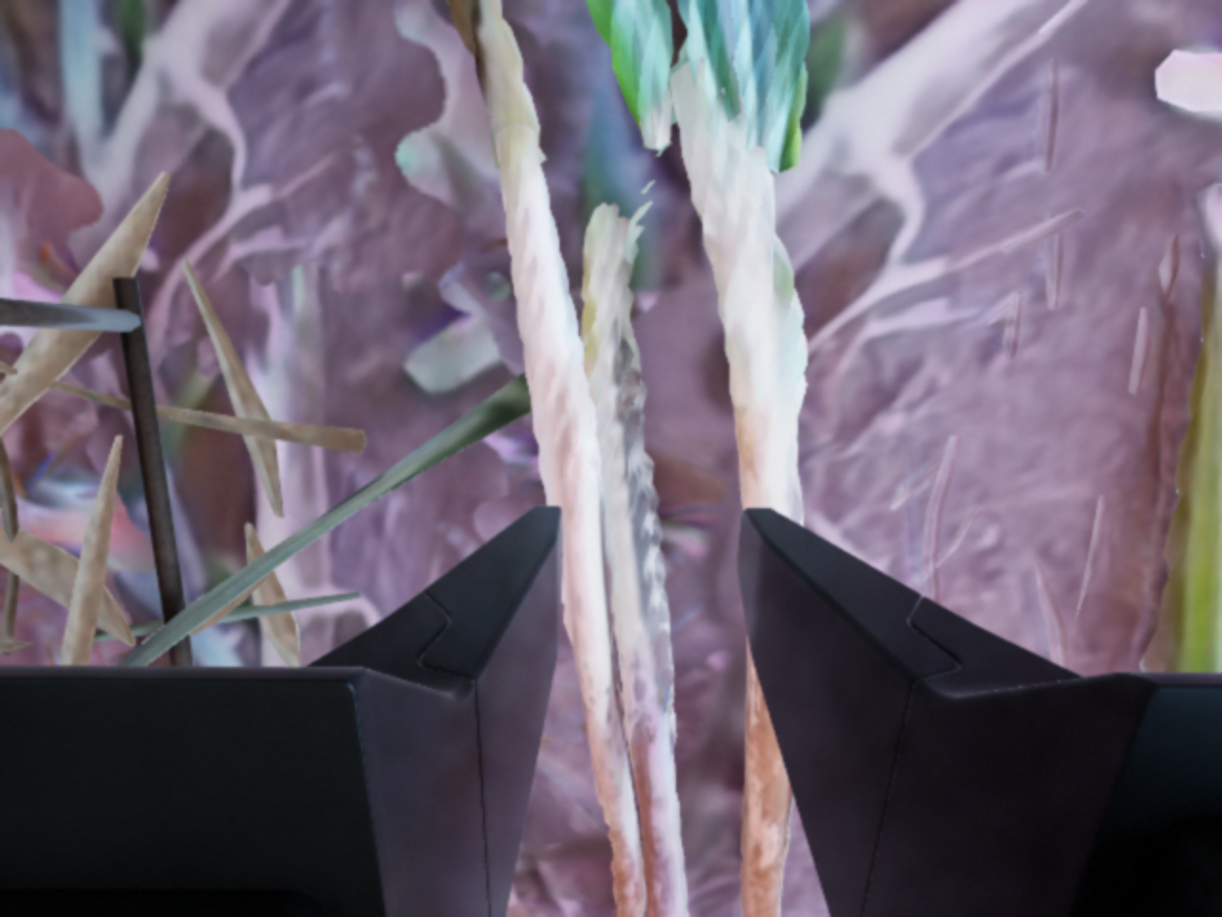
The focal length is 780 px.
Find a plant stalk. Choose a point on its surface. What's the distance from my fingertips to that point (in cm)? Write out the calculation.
Where the fingertips would meet: at (651, 541), depth ≈ 11.6 cm
Plant stalk: at (594, 663), depth ≈ 25.9 cm
Ahead = object depth - fingertip depth = 25.9 - 11.6 = 14.3 cm
Right of the fingertips ≈ -1.1 cm
Down from the fingertips ≈ 5.6 cm
Straight-line distance = √(ahead² + right² + down²) = √(14.3² + (-1.1)² + 5.6²) = 15.4 cm
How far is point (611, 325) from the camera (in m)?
0.256
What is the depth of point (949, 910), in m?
0.060
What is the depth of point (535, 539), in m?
0.096
